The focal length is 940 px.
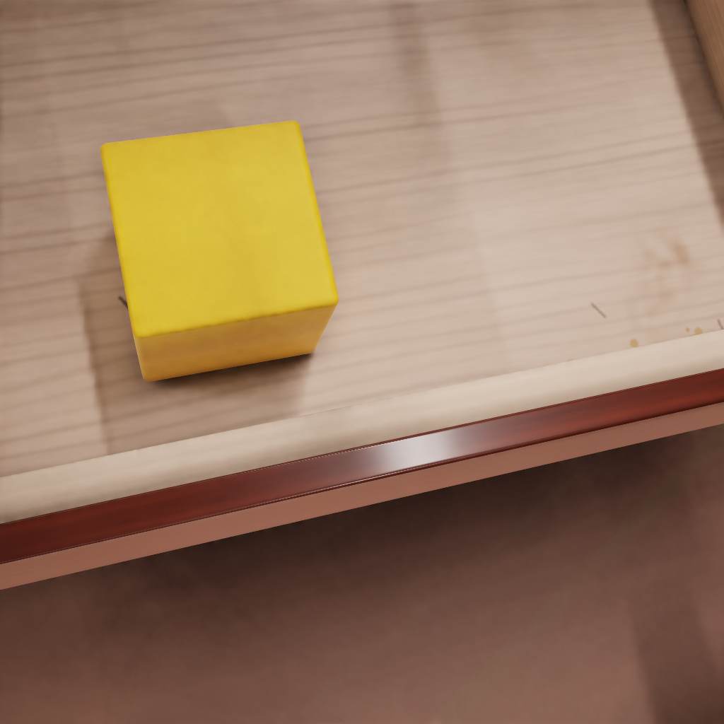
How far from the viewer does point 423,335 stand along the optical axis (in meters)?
0.28

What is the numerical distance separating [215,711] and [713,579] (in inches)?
6.35

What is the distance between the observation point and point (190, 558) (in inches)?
10.89

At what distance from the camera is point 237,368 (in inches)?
10.53

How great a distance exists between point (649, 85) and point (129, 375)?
0.639 ft

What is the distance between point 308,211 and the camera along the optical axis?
0.23 metres

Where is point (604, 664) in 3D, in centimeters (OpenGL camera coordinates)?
(7.5, -9.3, -29.0)

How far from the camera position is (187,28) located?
290 mm

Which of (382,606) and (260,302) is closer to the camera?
(260,302)

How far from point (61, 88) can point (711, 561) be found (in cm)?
25.0

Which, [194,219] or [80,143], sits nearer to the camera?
[194,219]

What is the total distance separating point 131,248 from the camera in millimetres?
220

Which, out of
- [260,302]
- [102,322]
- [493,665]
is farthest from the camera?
[493,665]

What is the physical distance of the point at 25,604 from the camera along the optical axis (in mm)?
266

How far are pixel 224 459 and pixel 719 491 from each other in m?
0.19

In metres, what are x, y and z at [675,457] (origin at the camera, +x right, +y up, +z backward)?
(0.103, -0.032, -0.311)

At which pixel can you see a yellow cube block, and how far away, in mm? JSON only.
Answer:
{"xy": [224, 211], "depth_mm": 226}

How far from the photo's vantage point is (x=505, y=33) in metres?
0.31
